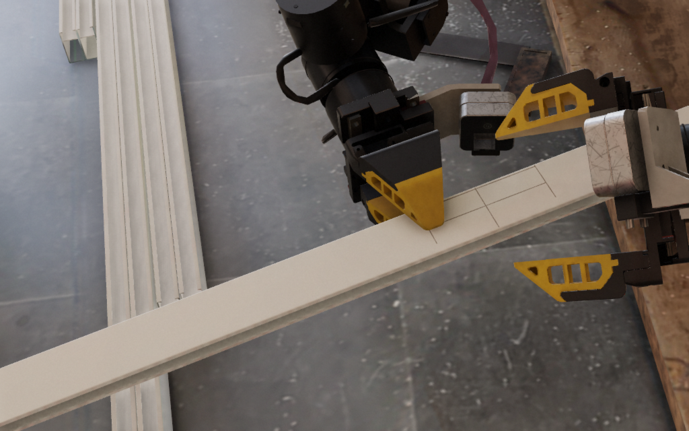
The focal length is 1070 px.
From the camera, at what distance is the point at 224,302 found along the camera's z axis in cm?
72.2

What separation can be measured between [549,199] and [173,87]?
1.452 ft

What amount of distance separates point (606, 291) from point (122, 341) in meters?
0.317

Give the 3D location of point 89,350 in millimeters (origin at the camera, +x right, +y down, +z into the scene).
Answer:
(-169, 89, 708)

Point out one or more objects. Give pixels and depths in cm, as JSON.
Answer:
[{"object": "white molding strip", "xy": [56, 374], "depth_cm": 69.9}]

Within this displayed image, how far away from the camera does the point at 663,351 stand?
0.784m

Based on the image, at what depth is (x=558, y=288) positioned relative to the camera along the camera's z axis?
24.36 inches

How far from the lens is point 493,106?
77.9 centimetres

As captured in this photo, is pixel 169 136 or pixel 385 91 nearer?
pixel 385 91

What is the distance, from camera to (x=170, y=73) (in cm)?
106.2

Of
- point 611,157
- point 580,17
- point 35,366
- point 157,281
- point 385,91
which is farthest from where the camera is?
point 580,17

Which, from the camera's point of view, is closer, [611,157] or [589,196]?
[611,157]

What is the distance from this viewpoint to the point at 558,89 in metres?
0.617

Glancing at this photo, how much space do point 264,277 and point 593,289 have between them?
0.761 ft

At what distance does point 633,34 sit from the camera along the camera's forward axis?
1.058 m

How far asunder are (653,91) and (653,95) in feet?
0.060

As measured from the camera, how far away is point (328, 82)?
0.821 metres

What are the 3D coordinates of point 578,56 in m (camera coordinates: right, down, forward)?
(0.228, -0.154, 1.041)
